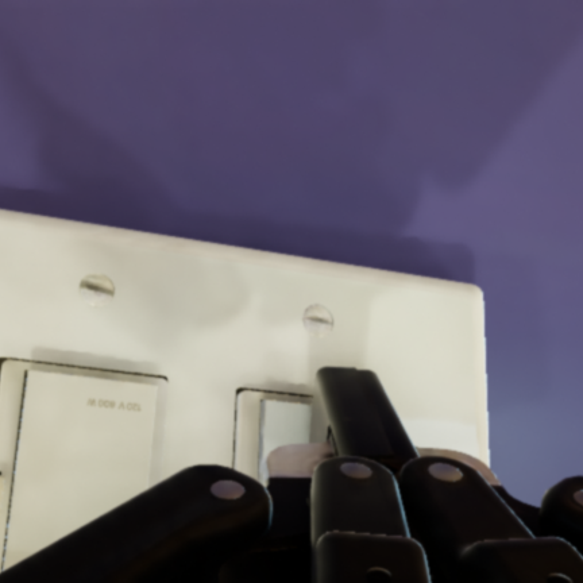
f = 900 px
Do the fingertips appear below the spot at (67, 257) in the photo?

Yes

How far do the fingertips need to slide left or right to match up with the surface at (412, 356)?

Right 0.7 inches

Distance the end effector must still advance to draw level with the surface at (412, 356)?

0.8 inches

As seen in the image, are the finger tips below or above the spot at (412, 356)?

Below

